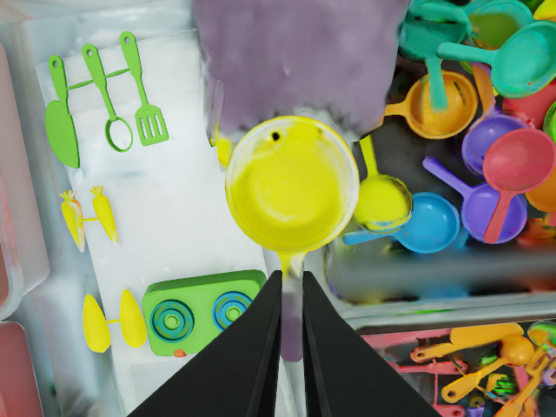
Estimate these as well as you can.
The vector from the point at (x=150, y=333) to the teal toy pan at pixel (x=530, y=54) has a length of 30.7 cm.
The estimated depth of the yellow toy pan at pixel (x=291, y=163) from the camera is 11.5 cm.
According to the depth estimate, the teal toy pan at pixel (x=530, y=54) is 18.5 cm from the camera.
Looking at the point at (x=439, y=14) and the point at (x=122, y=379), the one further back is the point at (x=122, y=379).
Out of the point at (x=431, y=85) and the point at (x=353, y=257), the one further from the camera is the point at (x=353, y=257).
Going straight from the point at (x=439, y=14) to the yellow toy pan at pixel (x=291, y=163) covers 16.2 cm.
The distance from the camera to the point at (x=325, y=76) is 16.7 cm.
